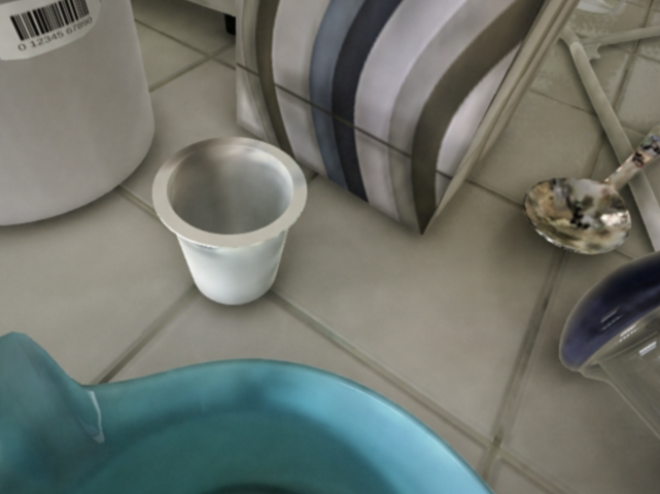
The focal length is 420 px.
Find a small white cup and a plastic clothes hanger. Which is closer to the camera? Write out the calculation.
Small white cup: pixel (233, 180), depth ≈ 15.1 cm
Plastic clothes hanger: pixel (604, 111), depth ≈ 24.8 cm
Compare the depths: 15.1 < 24.8
Closer: small white cup
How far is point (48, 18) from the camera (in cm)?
12.3
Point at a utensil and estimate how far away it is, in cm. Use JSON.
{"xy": [576, 228], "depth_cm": 18.9}
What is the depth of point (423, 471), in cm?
7.5
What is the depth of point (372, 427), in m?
0.078
